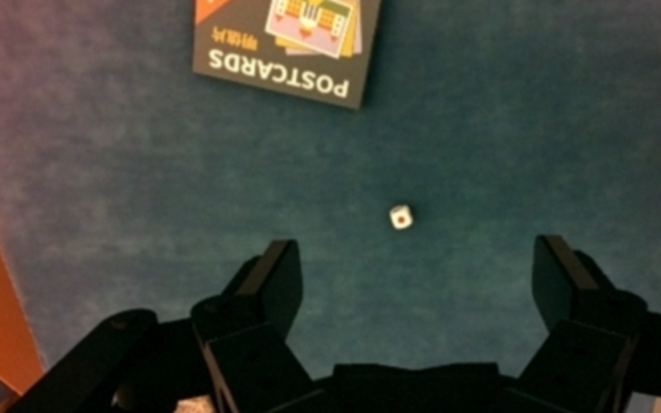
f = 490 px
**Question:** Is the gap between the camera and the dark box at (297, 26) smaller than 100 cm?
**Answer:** yes

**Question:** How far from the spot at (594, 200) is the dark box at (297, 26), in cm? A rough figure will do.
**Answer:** approx. 31 cm

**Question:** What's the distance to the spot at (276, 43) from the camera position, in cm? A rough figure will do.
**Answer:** approx. 42 cm

